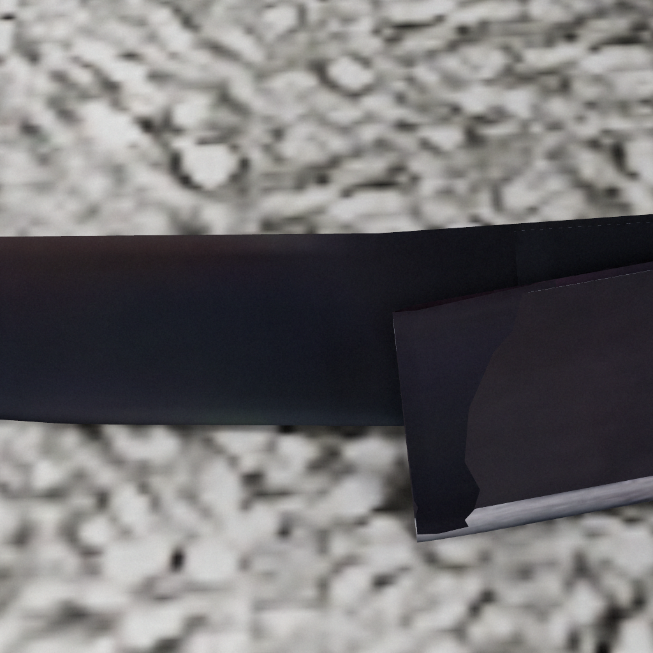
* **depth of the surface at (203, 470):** 58.0 cm
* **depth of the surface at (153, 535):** 56.7 cm
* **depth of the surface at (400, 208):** 64.4 cm
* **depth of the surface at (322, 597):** 55.1 cm
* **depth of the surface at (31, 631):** 54.8 cm
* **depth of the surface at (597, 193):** 64.4 cm
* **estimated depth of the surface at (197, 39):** 70.1 cm
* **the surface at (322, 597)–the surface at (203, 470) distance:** 4.8 cm
